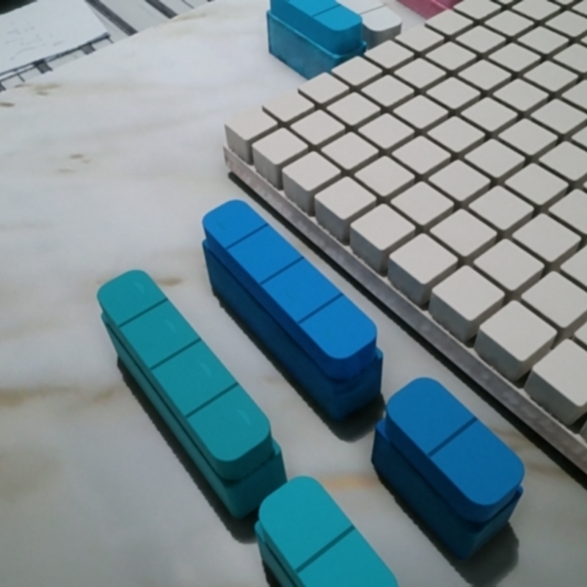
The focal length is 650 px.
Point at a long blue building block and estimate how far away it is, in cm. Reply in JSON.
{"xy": [291, 301], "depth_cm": 32.5}
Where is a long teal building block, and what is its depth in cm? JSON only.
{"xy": [166, 364], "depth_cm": 30.7}
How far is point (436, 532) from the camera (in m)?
0.301
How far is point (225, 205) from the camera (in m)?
0.371
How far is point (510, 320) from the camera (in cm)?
32.4
